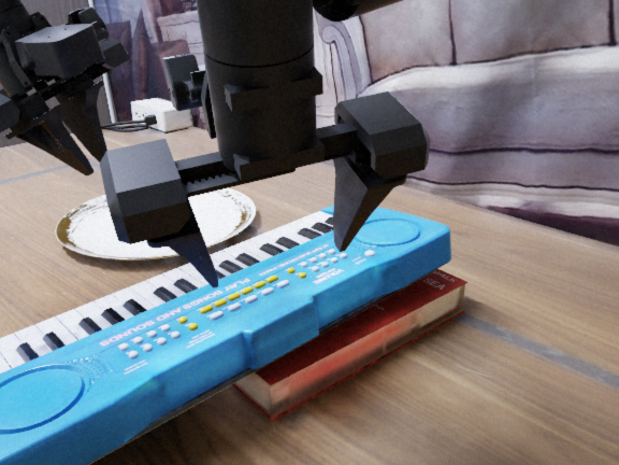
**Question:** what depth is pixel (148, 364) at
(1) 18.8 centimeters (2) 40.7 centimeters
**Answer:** (2) 40.7 centimeters

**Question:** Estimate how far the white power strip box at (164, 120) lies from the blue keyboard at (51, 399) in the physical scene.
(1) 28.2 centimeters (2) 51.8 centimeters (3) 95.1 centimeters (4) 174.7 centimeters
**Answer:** (3) 95.1 centimeters

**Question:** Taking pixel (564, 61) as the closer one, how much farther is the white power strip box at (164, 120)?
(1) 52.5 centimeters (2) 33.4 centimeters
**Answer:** (1) 52.5 centimeters

